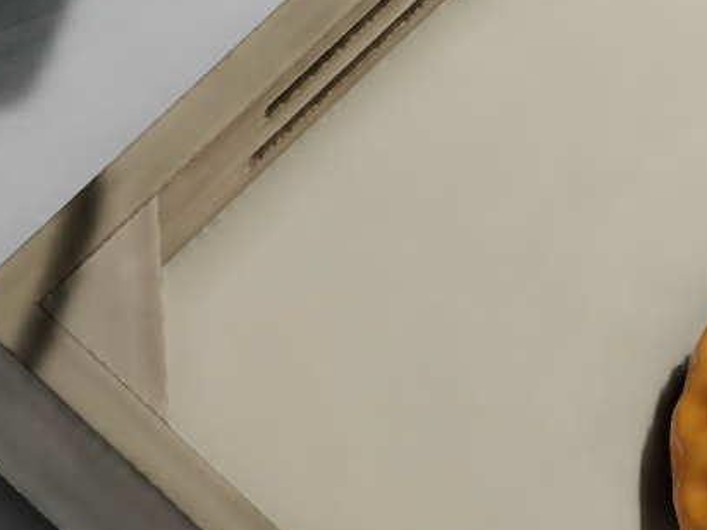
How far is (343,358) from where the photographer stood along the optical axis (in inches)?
40.81

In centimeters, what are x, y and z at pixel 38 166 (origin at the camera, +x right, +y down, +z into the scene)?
(-5.2, -1.6, 104.5)

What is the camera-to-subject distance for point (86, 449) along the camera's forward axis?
3.218ft

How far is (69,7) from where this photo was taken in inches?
41.59

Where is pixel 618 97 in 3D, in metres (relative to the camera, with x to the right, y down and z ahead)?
(0.045, -0.028, 1.061)

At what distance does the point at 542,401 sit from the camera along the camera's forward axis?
103.9 cm

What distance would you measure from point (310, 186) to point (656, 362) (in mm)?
65

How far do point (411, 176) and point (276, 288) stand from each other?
0.031 m

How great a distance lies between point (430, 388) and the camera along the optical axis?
3.402 feet

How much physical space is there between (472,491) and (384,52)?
77mm

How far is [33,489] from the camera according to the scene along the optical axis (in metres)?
1.013

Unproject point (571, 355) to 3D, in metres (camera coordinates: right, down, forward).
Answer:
(0.036, 0.015, 1.042)

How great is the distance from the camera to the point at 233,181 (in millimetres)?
1030

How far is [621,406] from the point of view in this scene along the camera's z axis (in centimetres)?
104.0

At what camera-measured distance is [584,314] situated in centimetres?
104.5
